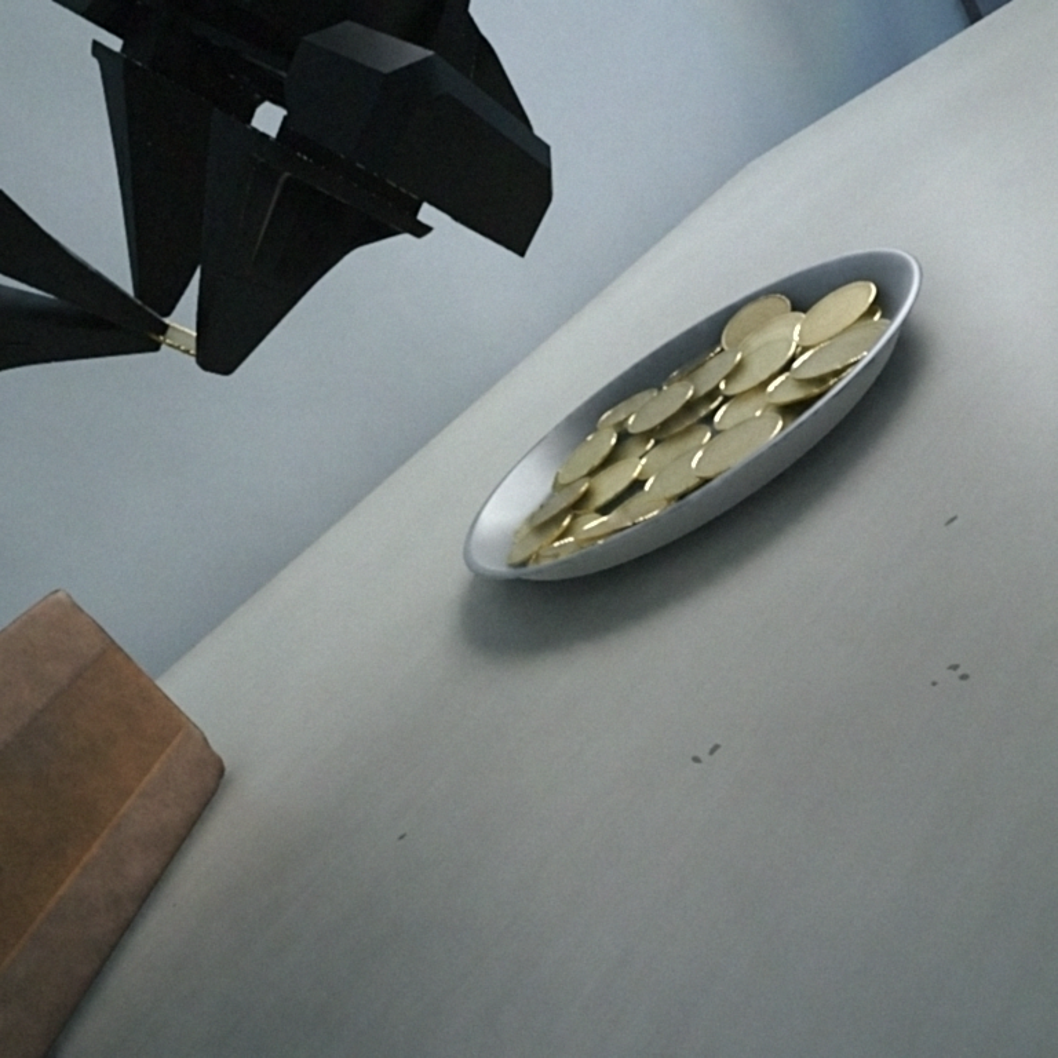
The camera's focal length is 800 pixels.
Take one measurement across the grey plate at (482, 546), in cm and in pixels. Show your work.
True size ≈ 18.2 cm
Edge pixels: (474, 574), (922, 274)
Apparent size = √((922 − 474)² + (574 − 274)²) = 539 px
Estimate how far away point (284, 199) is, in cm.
21.9
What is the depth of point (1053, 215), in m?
0.274
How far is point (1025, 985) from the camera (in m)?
0.095
